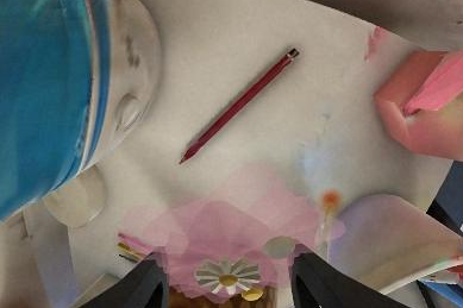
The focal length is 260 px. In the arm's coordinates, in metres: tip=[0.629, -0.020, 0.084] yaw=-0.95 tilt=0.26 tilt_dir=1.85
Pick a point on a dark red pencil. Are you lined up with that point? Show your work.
Dark red pencil: pixel (287, 58)
Spot straight below the gripper: (264, 146)
Offset right in the picture ~ 0.022 m
Offset up in the picture ~ 0.083 m
Picture right, in the arm's axes = (cos(yaw), sin(yaw)) = (cos(-0.95), sin(-0.95)) = (0.582, -0.813)
Picture up, in the arm's axes = (-sin(yaw), cos(yaw)) = (0.813, 0.582)
Move = offset right * picture right + offset up * picture up = 0.022 * (0.582, -0.813) + 0.083 * (0.813, 0.582) = (0.080, 0.030) m
Target = tip + move = (0.629, -0.020) + (0.080, 0.030) = (0.709, 0.010) m
Length of the move = sqrt(0.080**2 + 0.030**2) = 0.085 m
Lined up (within 0.02 m)? 0.085 >= 0.02, so no
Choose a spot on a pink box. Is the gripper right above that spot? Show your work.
Pink box: pixel (443, 110)
Spot straight below the gripper: (264, 146)
Offset right in the picture ~ 0.142 m
Offset up in the picture ~ 0.052 m
Picture right, in the arm's axes = (cos(yaw), sin(yaw)) = (cos(-0.95), sin(-0.95)) = (0.582, -0.813)
Picture up, in the arm's axes = (-sin(yaw), cos(yaw)) = (0.813, 0.582)
Move = offset right * picture right + offset up * picture up = 0.142 * (0.582, -0.813) + 0.052 * (0.813, 0.582) = (0.125, -0.085) m
Target = tip + move = (0.629, -0.020) + (0.125, -0.085) = (0.754, -0.105) m
Length of the move = sqrt(0.125**2 + (-0.085)**2) = 0.151 m
Lined up (within 0.02 m)? 0.151 >= 0.02, so no
